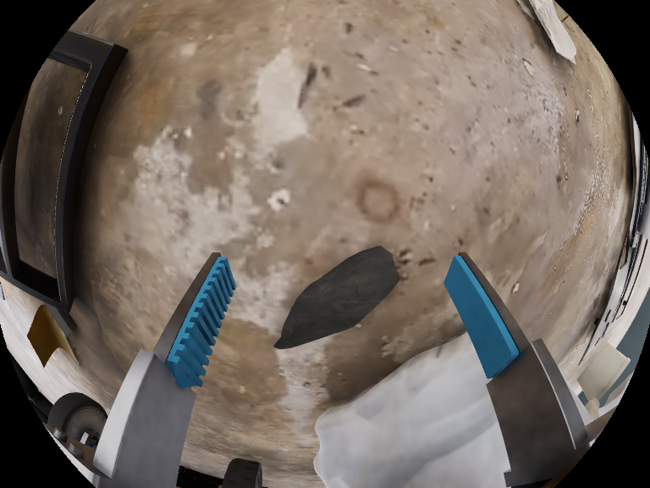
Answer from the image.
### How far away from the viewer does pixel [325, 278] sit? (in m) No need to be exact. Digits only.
0.13

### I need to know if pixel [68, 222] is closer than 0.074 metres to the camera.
no

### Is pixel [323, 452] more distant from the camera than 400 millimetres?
no

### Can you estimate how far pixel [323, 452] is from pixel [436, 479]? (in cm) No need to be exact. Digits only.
13

